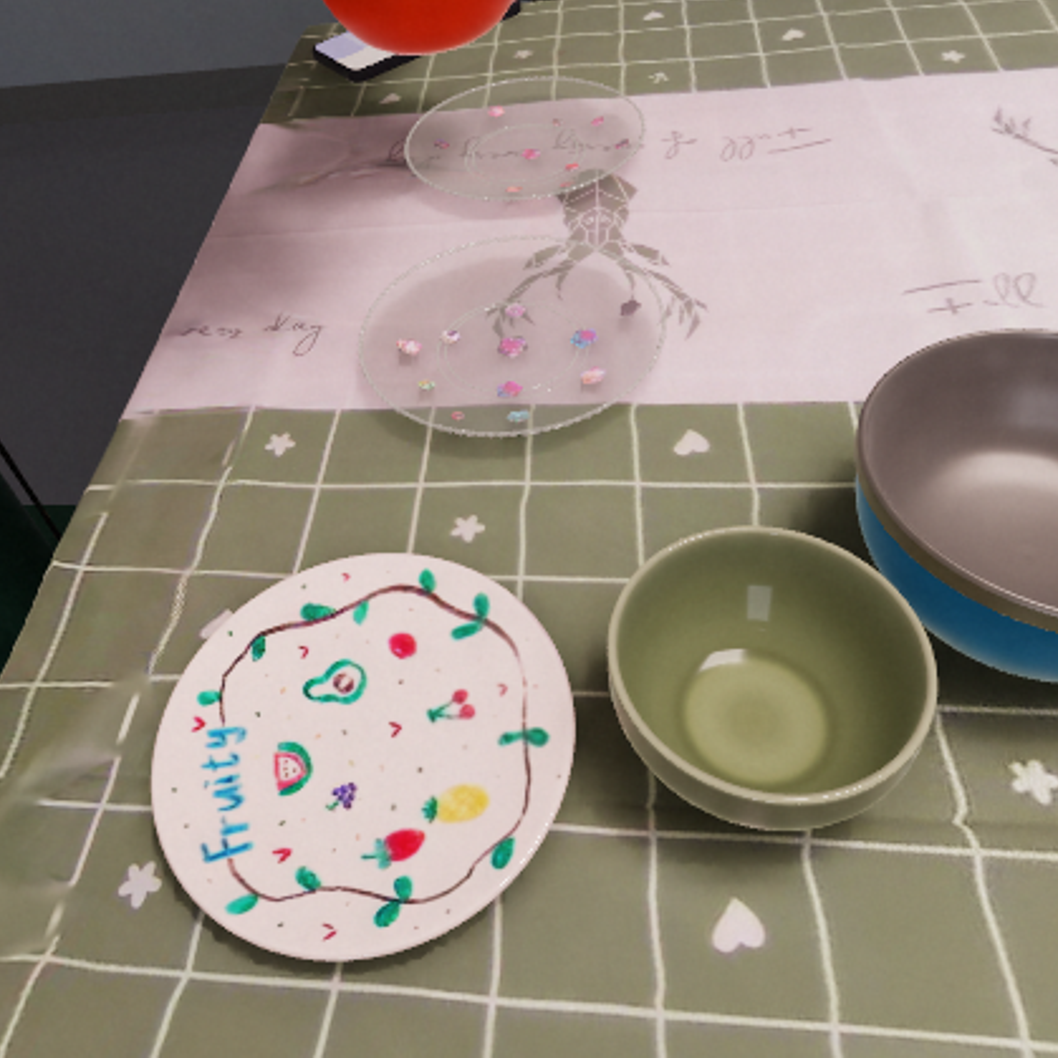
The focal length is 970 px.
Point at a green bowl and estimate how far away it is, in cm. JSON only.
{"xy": [728, 667], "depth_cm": 32.7}
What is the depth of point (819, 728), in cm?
30.7
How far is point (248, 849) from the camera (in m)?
0.30
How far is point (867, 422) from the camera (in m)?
0.32
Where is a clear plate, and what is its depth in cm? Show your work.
Position in the image: (536, 326)
Edges: (358, 335), (665, 335)
Span in pixels = 665 − 358 = 307 px
Physical span ≈ 14.6 cm
Distance from the camera = focal length × physical span ÷ span in pixels = 970 × 14.6 ÷ 307 = 46.1 cm
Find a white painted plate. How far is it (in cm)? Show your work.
Position in the image: (382, 819)
Edges: (207, 912), (518, 601)
Span in pixels = √((518 − 207)² + (912 − 601)²) = 440 px
Physical span ≈ 14.0 cm
Distance from the camera = focal length × physical span ÷ span in pixels = 970 × 14.0 ÷ 440 = 30.9 cm
